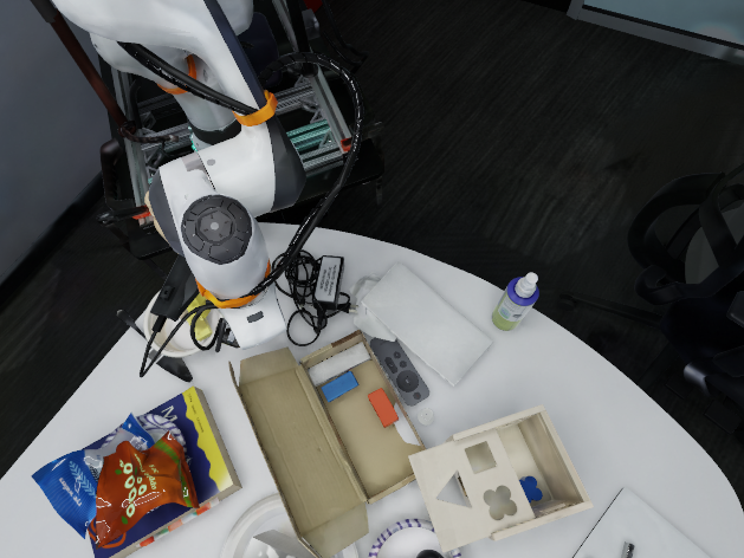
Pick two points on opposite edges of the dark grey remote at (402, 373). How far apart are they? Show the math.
True size ≈ 13.1 cm
Edges: (381, 339), (420, 401)
Apparent size = √((420 − 381)² + (401 − 339)²) = 73 px
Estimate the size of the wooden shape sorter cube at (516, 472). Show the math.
True size ≈ 20.7 cm
Edges: (425, 504), (568, 455)
Apparent size = √((568 − 425)² + (504 − 455)²) = 151 px
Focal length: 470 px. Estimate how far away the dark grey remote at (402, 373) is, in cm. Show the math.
Depth = focal length × true size ÷ apparent size = 470 × 13.1 ÷ 73 = 84.3 cm
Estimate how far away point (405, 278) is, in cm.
91.2
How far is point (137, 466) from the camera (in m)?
0.714
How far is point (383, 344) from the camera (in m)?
0.875
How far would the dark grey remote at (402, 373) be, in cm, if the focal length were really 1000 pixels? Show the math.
Depth = focal length × true size ÷ apparent size = 1000 × 13.1 ÷ 73 = 179.5 cm
